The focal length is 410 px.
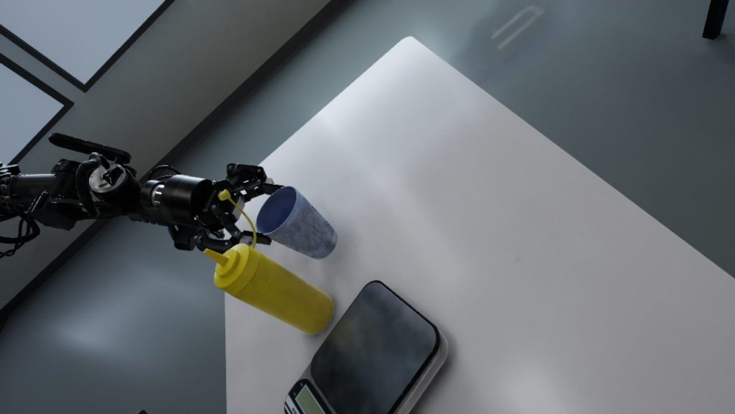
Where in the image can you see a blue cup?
(298, 223)

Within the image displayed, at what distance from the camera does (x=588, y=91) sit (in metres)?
1.490

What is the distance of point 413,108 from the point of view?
0.754m

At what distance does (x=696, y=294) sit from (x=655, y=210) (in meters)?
0.936

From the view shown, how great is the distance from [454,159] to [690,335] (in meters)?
0.357

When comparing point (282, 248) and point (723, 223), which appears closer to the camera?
point (282, 248)

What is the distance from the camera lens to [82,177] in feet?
1.790

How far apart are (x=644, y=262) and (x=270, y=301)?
0.412 meters

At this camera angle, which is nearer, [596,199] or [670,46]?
[596,199]

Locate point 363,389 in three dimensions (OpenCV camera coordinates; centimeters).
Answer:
(-0.4, 20.0, 44.8)

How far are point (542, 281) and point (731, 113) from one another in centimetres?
115.7

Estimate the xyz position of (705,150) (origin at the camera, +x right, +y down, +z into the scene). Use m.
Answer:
(0.943, -0.157, 1.139)

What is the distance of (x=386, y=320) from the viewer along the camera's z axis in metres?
0.480

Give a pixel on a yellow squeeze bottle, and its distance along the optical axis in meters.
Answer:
[309, 315], 0.557 meters

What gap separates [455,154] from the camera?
2.040ft

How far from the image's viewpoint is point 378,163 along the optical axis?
724 millimetres

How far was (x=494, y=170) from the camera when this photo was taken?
0.558m

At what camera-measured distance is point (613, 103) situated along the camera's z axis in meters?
1.400

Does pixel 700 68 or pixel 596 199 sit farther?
pixel 700 68
